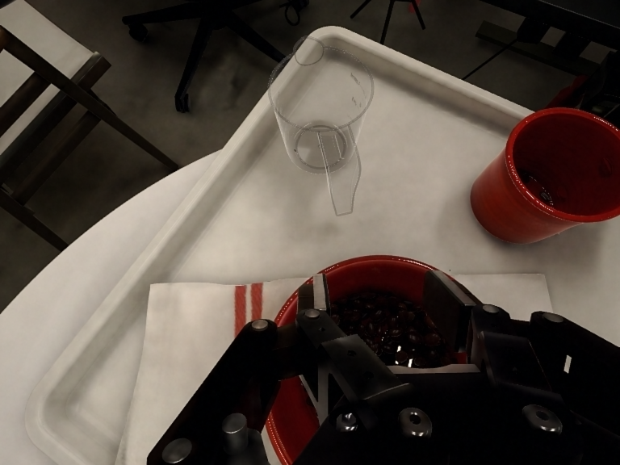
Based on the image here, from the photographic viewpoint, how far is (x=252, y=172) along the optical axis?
32.6 cm

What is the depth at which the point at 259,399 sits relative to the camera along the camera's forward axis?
0.101 metres

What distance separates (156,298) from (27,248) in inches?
45.30

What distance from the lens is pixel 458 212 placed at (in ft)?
1.008

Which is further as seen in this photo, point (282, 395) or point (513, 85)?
point (513, 85)

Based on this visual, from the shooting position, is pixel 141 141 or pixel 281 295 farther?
pixel 141 141

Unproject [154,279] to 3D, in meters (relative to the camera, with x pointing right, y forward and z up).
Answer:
(-0.135, 0.285, -0.041)

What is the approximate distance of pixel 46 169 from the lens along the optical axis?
772 mm

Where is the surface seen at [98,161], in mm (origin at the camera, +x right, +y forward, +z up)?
(-758, 1179, 254)

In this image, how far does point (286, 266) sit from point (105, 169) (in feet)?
3.780

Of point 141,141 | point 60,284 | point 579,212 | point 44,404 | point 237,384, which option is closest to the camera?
point 237,384

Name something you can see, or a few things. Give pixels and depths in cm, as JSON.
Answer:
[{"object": "clear measuring cup", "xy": [315, 97], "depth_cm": 31.5}, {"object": "dark beans", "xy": [402, 354], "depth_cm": 24.7}, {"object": "red mug", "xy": [590, 179], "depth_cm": 26.5}, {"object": "office chair", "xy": [224, 17], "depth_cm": 118.0}]

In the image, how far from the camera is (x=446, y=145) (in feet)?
1.081

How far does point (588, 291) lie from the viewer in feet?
0.925

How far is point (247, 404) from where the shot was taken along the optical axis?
0.300ft

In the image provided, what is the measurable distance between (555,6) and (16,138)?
972mm

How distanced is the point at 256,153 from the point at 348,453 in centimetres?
29.6

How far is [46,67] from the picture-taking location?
2.046 feet
